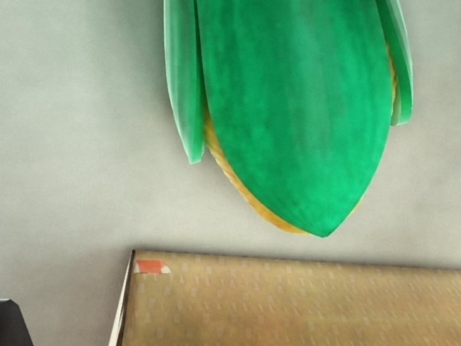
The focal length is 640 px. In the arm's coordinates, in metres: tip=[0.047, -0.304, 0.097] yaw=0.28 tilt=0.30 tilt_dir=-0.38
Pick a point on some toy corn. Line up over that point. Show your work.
Toy corn: pixel (233, 31)
Going straight down, the gripper lands at: (219, 143)
Gap right in the picture ≈ 0.003 m
Gap up in the picture ≈ 0.025 m
Picture right, in the arm's axes = (cos(yaw), sin(yaw)) = (cos(0.28), sin(0.28)) = (0.961, 0.276)
Picture up, in the arm's axes = (-sin(yaw), cos(yaw)) = (-0.276, 0.961)
Move = gap right × picture right + gap up × picture up = 0.003 × (0.961, 0.276) + 0.025 × (-0.276, 0.961) = (-0.004, 0.025) m
Target = tip + move = (0.047, -0.304) + (-0.004, 0.025) = (0.043, -0.279) m
Distance to move = √((-0.004)² + 0.025²) = 0.025 m
Lined up before the move (within 0.02 m)? 0.025 ≥ 0.02, so no
